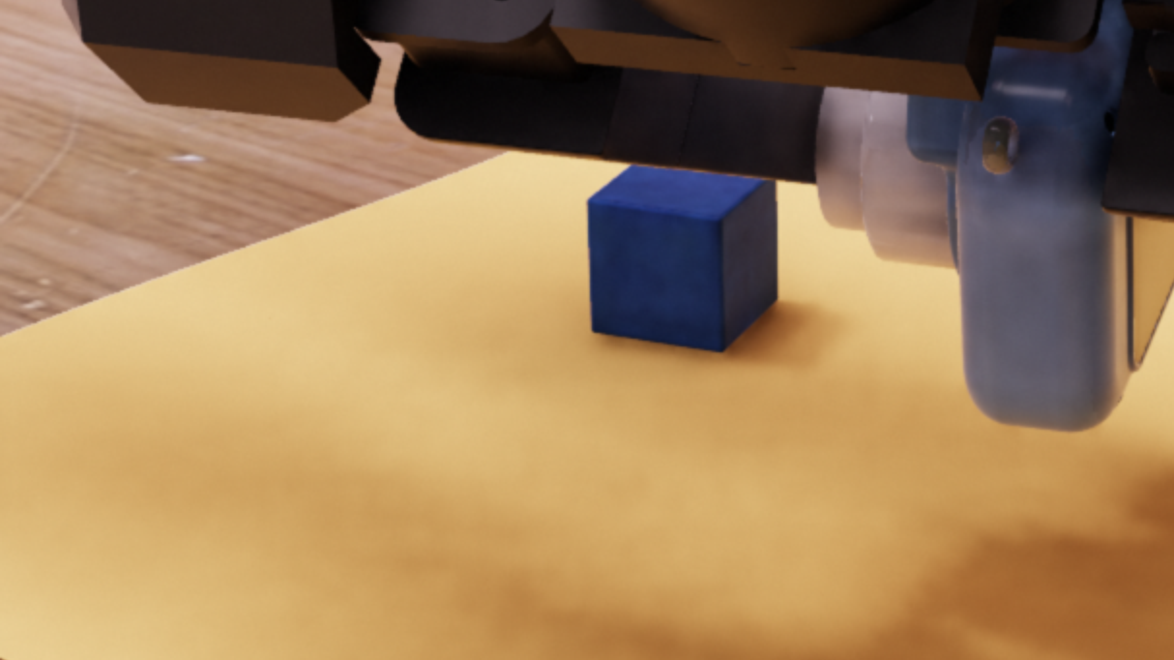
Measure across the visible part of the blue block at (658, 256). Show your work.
True size ≈ 3.5 cm
Endpoints: (588, 249), (777, 268)
Apparent size = √((777 - 588)² + (268 - 249)²) = 190 px
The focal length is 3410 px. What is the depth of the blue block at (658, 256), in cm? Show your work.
Distance = focal length · true size / apparent size = 3410 · 3.5 / 190 = 62.8 cm
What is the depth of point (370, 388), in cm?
56.7
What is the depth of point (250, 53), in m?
0.40
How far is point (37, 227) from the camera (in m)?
0.64
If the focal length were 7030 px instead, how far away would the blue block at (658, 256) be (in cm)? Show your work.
Distance = focal length · true size / apparent size = 7030 · 3.5 / 190 = 129.5 cm
